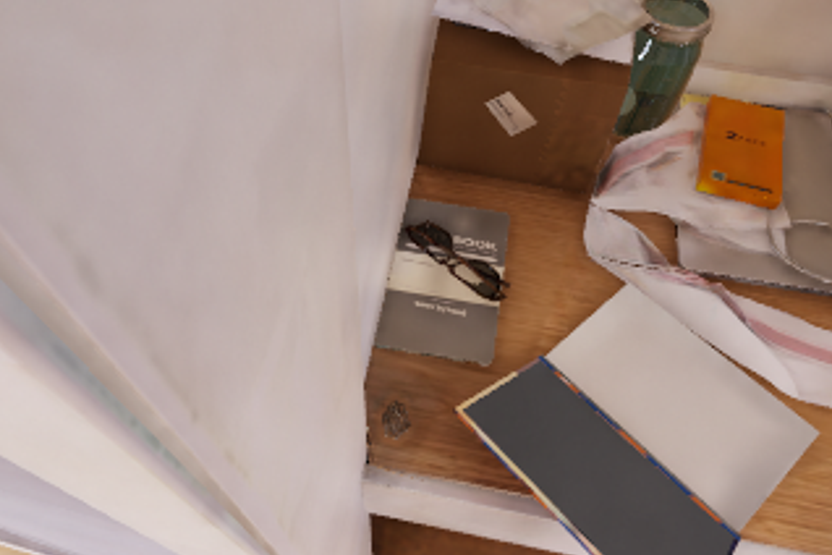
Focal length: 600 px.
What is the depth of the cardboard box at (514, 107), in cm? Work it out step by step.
Actual span ~ 21.3 cm
Endpoints: (426, 90), (614, 128)
Span in pixels = sqrt((614 - 426)**2 + (128 - 90)**2) = 192 px
Distance = focal length * actual span / span in pixels = 600 * 21.3 / 192 = 66.6 cm
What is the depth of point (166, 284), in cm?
12.4
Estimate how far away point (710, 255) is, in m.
0.70
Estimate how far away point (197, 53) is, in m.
0.12
